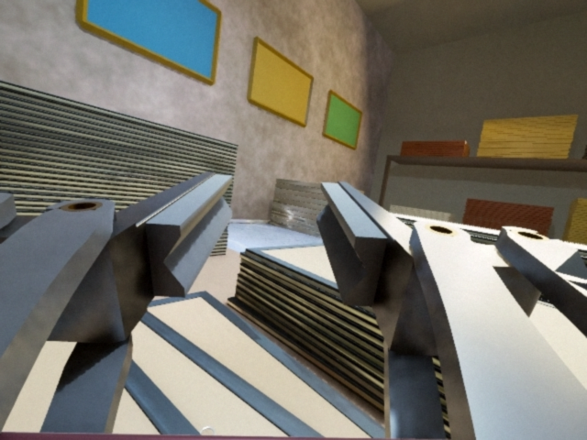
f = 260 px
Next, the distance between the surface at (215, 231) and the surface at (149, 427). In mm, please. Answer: About 190 mm apart.
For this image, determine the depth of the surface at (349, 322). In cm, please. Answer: Close to 33.7 cm.
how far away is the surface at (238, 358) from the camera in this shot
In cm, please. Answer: It's about 31.1 cm away.
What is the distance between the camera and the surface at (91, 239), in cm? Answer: About 3.6 cm.
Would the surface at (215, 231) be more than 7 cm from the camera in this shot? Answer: Yep
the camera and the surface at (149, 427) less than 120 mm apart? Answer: Nope
